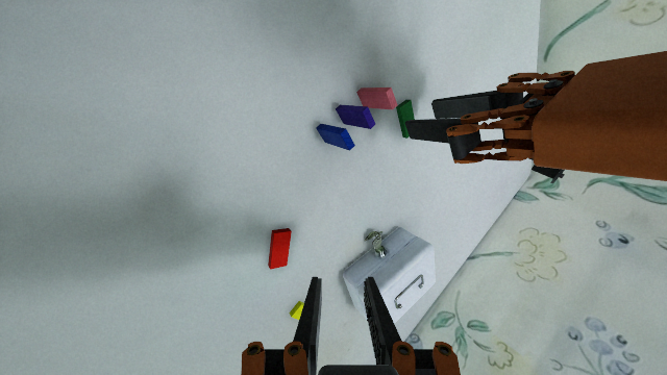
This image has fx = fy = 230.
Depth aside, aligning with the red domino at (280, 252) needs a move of 6.2 centimeters to the left and 0.3 centimeters up.
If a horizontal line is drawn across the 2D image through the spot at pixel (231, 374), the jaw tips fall above it.
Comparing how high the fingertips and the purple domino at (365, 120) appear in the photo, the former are lower.
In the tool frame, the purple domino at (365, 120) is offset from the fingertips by 2.1 centimeters to the right, 13.4 centimeters up and 4.5 centimeters forward.
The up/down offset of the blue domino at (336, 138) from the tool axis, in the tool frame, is 11.9 centimeters up.
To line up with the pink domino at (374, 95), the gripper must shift right.
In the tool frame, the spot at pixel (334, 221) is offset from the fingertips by 0.7 centimeters to the left, 2.3 centimeters up and 10.3 centimeters forward.
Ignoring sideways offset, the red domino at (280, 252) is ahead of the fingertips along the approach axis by 6.2 centimeters.
